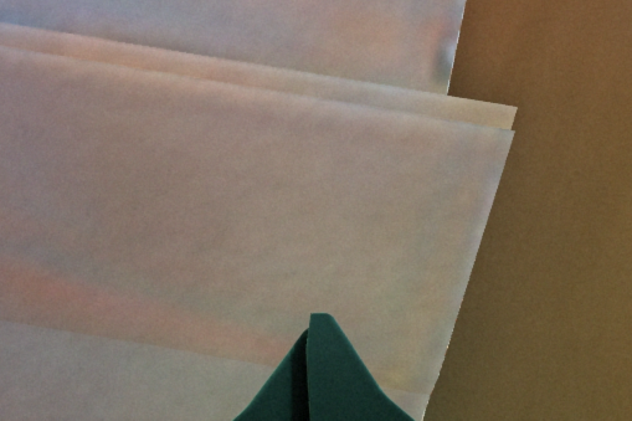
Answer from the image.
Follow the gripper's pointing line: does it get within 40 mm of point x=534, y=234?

no

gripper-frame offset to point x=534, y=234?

right 6.0 cm, down 2.9 cm and forward 9.0 cm

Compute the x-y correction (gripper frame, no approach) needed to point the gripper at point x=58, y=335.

left 5.4 cm and down 1.9 cm

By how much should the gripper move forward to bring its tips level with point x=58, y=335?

3.0 cm

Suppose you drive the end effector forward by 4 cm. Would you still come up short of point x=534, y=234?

yes

